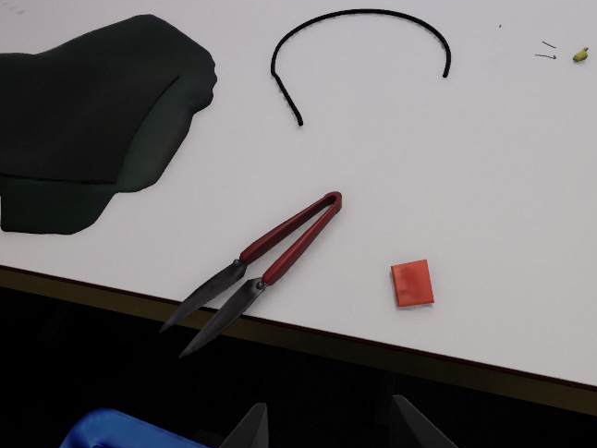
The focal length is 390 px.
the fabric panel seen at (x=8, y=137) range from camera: 26.9 cm
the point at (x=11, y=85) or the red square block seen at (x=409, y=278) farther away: The point at (x=11, y=85)
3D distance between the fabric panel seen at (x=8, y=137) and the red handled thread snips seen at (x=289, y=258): 22.1 cm
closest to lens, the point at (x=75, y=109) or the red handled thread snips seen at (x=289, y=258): The red handled thread snips seen at (x=289, y=258)
